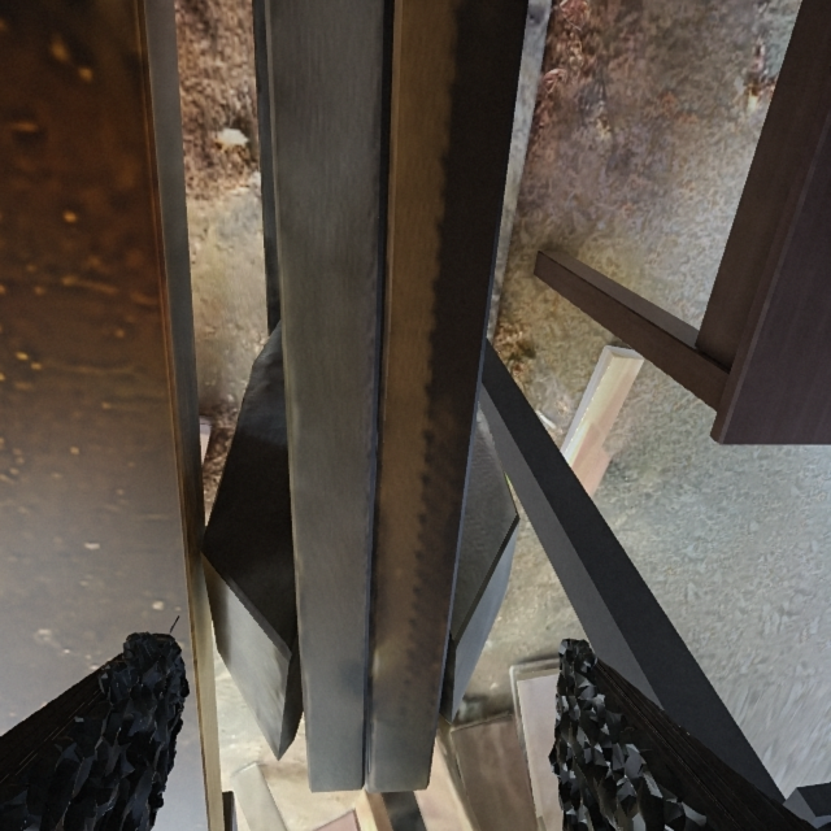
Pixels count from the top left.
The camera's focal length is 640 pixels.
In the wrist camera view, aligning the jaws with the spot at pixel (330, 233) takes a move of 0.006 meters left and 0.059 meters up.
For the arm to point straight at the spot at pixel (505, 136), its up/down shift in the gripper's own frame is 0.073 meters up.
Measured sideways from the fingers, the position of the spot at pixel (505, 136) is 0.022 meters right.
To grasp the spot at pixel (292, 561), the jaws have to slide left.
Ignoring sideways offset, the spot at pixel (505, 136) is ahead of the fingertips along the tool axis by 0.035 meters.
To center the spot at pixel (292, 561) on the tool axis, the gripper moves 0.024 meters left and 0.031 meters down.
